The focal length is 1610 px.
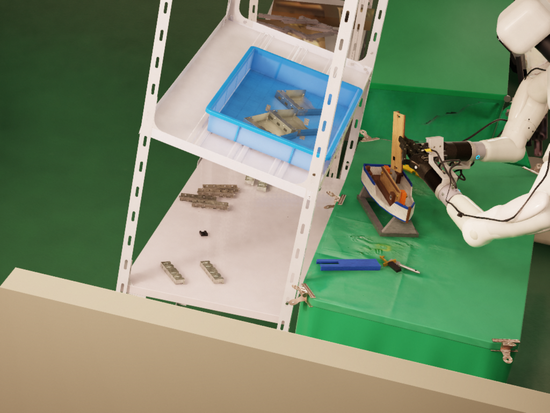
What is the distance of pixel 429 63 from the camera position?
6.165 m

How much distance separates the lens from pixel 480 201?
5.047 metres

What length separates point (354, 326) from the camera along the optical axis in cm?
431.8

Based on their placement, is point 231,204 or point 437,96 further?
point 437,96

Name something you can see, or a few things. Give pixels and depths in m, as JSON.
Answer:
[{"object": "hull", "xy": [368, 179], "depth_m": 4.821}, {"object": "plank", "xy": [398, 151], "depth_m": 4.727}]

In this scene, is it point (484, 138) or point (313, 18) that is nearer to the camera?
point (484, 138)

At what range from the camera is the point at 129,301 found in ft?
9.483

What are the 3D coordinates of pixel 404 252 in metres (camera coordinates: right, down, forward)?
(0.373, 0.133, 4.644)

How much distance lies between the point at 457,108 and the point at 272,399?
328.9 centimetres

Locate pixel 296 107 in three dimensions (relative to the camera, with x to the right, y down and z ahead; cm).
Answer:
(6.2, -28.6, 466.8)

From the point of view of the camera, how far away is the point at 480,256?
4.698 meters

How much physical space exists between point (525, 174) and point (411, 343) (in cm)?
119.5

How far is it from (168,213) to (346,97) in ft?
2.136

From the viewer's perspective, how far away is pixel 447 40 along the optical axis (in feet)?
21.167

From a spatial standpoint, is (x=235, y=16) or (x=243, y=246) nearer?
(x=243, y=246)

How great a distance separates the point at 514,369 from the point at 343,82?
1357 mm

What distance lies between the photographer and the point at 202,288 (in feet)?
14.850

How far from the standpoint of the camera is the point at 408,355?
4.321 m
